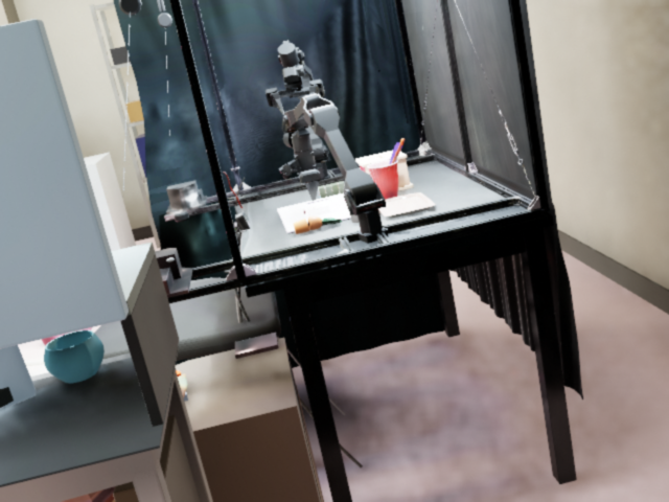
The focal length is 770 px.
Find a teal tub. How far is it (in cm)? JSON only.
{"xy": [82, 359], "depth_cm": 141.6}
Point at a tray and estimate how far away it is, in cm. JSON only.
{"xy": [416, 200], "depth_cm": 227.8}
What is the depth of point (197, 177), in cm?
300.0
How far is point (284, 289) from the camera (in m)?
1.85
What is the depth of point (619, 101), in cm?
297.0
